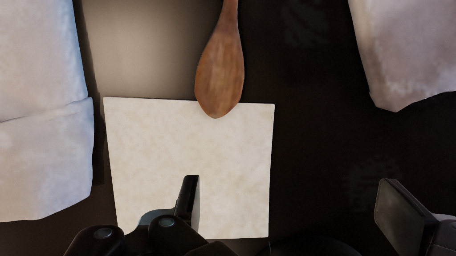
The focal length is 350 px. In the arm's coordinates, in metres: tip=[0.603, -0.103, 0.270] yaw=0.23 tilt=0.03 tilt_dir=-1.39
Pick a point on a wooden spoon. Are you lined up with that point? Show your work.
Wooden spoon: at (219, 81)
Going straight down, the gripper lands at: (256, 95)
Gap right in the image ~ -0.035 m
Gap up in the image ~ 0.015 m
Image right, in the arm's axes = (cos(yaw), sin(yaw)) = (cos(0.23), sin(0.23)) = (0.974, 0.228)
Image up, in the arm's axes = (-sin(yaw), cos(yaw)) = (-0.228, 0.974)
Move = gap right * image right + gap up * image up = -0.035 * (0.974, 0.228) + 0.015 * (-0.228, 0.974) = (-0.038, 0.007) m
Goal = tip + move = (0.603, -0.103) + (-0.038, 0.007) = (0.565, -0.096) m
Length of the move = sqrt((-0.038)**2 + 0.007**2) = 0.039 m
Lined up (within 0.02 m)? 0.039 >= 0.02, so no
